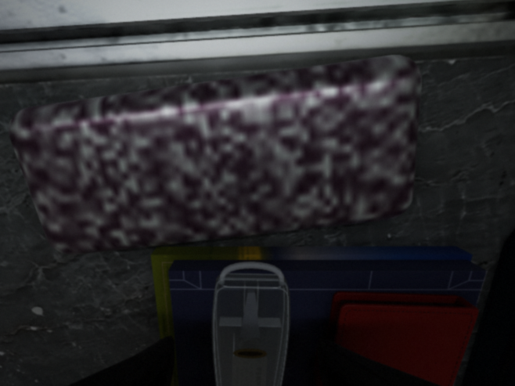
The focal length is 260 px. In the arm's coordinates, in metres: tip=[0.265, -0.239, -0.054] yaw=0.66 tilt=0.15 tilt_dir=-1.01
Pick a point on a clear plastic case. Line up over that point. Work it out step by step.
Clear plastic case: pixel (250, 312)
Spot straight below the gripper: (245, 332)
Offset right in the image ≈ 0.003 m
Offset up in the image ≈ 0.013 m
Image right, in the arm's axes = (cos(yaw), sin(yaw)) = (cos(0.66), sin(0.66)) = (0.790, 0.613)
Image up, in the arm's axes = (-sin(yaw), cos(yaw)) = (-0.613, 0.790)
Move = offset right * image right + offset up * image up = 0.003 * (0.790, 0.613) + 0.013 * (-0.613, 0.790) = (-0.006, 0.012) m
Target = tip + move = (0.265, -0.239) + (-0.006, 0.012) = (0.259, -0.227) m
Length of the move = sqrt((-0.006)^2 + 0.012^2) = 0.013 m
Lined up before moving (within 0.02 m)? 0.013 < 0.02, so yes
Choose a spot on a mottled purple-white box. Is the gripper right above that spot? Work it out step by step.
Mottled purple-white box: pixel (113, 182)
Spot straight below the gripper: (245, 332)
Offset right in the image ≈ -0.066 m
Offset up in the image ≈ 0.080 m
Image right, in the arm's axes = (cos(yaw), sin(yaw)) = (cos(0.66), sin(0.66)) = (0.790, 0.613)
Image up, in the arm's axes = (-sin(yaw), cos(yaw)) = (-0.613, 0.790)
Move = offset right * image right + offset up * image up = -0.066 * (0.790, 0.613) + 0.080 * (-0.613, 0.790) = (-0.101, 0.023) m
Target = tip + move = (0.265, -0.239) + (-0.101, 0.023) = (0.164, -0.216) m
Length of the move = sqrt((-0.101)^2 + 0.023^2) = 0.104 m
Lined up (within 0.02 m)? 0.104 >= 0.02, so no
